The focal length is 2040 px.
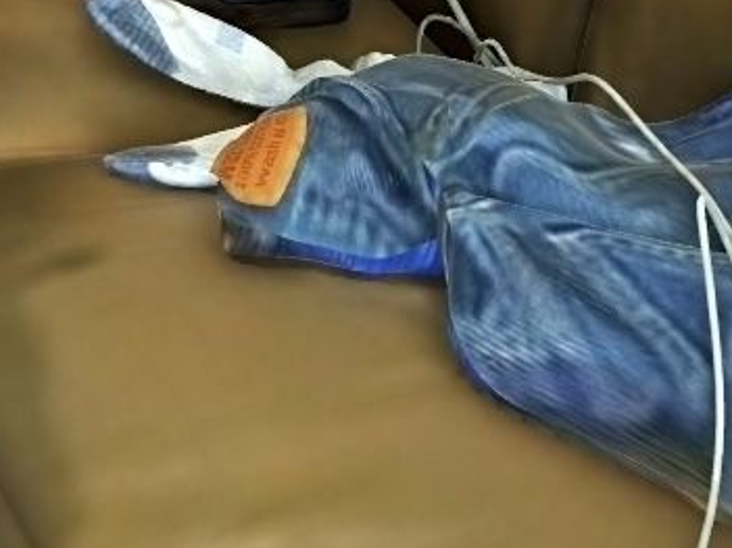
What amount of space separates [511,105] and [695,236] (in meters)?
0.117

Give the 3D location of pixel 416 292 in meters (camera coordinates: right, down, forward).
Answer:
(0.026, 0.010, 1.075)

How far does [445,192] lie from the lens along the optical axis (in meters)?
1.054

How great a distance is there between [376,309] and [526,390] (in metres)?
0.100

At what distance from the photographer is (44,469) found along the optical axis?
0.951 m

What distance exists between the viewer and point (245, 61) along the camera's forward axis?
131.0cm

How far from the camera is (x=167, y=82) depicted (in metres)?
1.305

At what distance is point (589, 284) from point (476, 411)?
8.3 centimetres

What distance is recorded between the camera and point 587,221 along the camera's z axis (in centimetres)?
105.1

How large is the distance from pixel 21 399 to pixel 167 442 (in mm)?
82

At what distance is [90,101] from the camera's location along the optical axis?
1267 millimetres

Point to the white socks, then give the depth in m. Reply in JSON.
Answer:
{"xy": [230, 51], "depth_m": 1.314}

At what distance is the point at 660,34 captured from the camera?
4.140ft

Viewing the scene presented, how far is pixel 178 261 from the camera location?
3.478 ft

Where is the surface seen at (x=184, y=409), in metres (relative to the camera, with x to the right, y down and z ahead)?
(-0.086, 0.065, 0.971)
